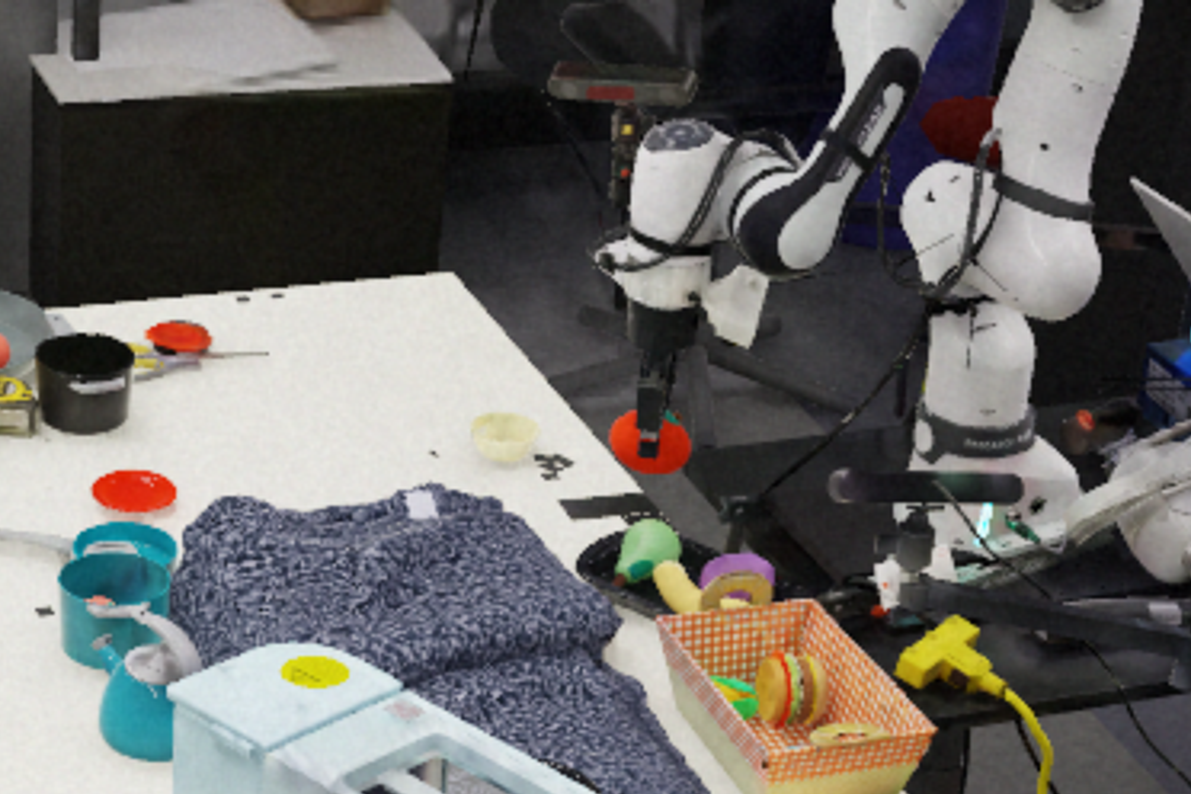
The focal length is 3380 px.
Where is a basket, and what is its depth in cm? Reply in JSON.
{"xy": [872, 715], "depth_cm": 334.7}
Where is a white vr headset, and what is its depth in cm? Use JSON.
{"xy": [1170, 536], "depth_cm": 362.1}
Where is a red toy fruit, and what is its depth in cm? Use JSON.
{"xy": [622, 427], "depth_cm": 354.2}
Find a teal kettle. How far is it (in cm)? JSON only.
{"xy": [145, 728], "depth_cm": 326.1}
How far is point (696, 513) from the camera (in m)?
5.49
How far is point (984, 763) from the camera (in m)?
4.88
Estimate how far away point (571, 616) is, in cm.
343.7
